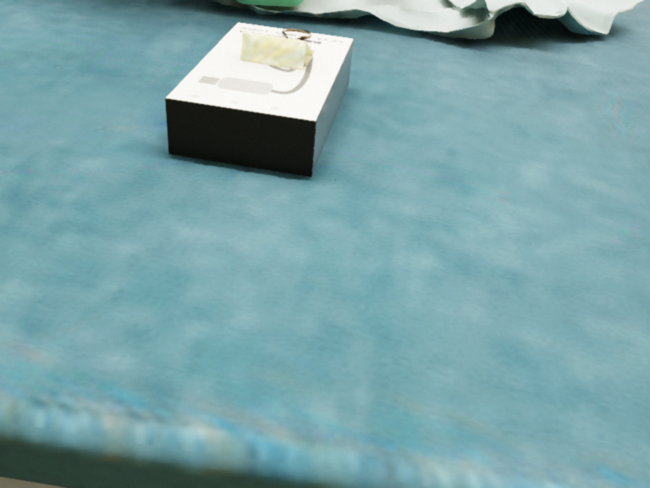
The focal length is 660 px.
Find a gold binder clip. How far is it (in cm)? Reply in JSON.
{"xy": [253, 51], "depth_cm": 32.6}
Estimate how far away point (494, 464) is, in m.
0.182
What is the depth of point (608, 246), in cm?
27.3
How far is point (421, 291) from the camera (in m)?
0.239
